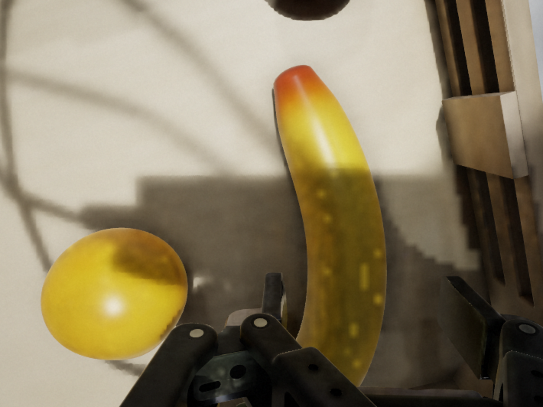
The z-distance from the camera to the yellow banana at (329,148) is 15.9 cm.
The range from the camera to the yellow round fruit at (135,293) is 15.2 cm.
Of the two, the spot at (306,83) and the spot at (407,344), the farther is the spot at (407,344).
